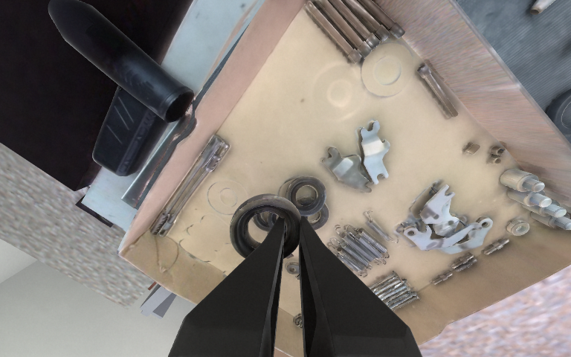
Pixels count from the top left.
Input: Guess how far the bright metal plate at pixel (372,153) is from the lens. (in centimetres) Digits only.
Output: 19.9
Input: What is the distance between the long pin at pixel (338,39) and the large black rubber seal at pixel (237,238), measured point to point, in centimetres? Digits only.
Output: 17.6
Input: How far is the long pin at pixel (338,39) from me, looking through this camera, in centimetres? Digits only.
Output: 16.5
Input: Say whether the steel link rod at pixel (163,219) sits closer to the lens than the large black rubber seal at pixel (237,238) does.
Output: no
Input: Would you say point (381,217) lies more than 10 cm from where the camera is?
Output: yes
